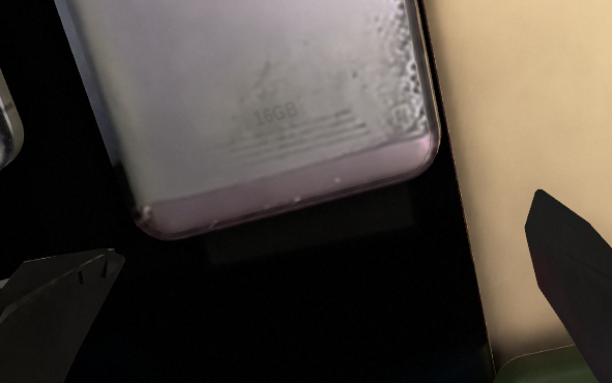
(1) what depth is the point at (198, 195) at
Solution: 156 mm
(2) distance camera the point at (49, 328)
Solution: 104 mm
(3) how much deeper in the frame is the point at (194, 337) than the point at (180, 93)
Solution: 28 mm
(4) I'd like the distance from the camera to the point at (566, 372).
Solution: 175 mm
(5) what is distance of the point at (231, 61) to the camera
Solution: 148 mm
(6) Taking depth into account, what's the distance between the point at (231, 61) and the point at (194, 337)?
Solution: 70 mm
